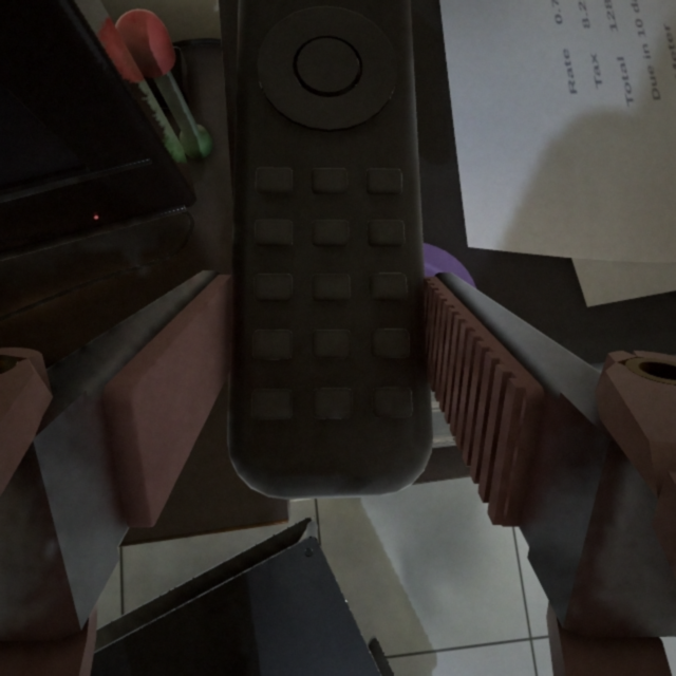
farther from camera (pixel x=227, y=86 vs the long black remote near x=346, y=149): pixel x=227, y=86
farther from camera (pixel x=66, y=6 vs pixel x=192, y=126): pixel x=192, y=126
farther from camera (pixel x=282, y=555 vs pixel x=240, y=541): pixel x=240, y=541
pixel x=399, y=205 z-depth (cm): 10.1
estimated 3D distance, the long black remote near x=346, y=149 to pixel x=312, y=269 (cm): 2.9
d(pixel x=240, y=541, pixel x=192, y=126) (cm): 89.1
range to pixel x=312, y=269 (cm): 9.7
